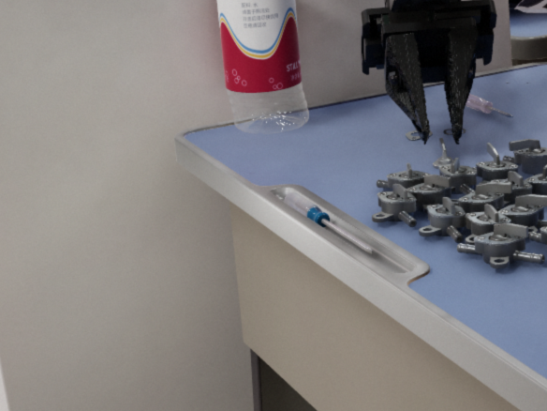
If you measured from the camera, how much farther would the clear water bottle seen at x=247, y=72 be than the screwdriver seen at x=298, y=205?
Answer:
About 18.2 cm further away.
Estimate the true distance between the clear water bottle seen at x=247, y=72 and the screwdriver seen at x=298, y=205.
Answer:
Somewhere around 21.5 cm.
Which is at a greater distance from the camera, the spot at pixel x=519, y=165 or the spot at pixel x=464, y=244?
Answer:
I think the spot at pixel x=519, y=165.
